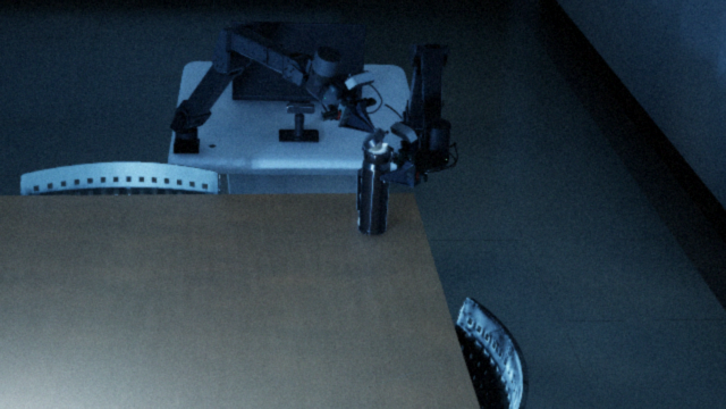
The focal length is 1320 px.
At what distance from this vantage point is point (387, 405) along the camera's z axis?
2422 mm

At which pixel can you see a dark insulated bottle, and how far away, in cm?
(372, 184), 301.2 cm

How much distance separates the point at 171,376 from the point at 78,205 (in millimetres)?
822

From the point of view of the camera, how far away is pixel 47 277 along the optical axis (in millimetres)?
2826

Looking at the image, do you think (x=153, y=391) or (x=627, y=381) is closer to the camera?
(x=153, y=391)

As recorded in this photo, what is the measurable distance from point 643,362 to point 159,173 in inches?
65.48

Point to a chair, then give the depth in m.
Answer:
[143, 169], 3.290 m

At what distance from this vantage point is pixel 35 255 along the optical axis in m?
2.921

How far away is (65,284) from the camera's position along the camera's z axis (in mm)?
2801

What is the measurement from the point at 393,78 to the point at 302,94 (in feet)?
1.175

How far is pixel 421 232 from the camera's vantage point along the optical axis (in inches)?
121.97

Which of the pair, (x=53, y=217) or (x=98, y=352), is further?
(x=53, y=217)

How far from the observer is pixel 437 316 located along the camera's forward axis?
2.732m

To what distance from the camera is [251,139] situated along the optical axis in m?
3.604

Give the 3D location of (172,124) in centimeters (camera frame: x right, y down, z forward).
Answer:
(-50.1, -21.1, 347.3)

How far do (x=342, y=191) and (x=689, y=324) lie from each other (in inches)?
52.54

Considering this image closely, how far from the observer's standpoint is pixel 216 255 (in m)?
2.953

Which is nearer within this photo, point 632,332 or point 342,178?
point 342,178

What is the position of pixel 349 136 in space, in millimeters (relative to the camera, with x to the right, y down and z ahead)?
(-36, -187, 3649)
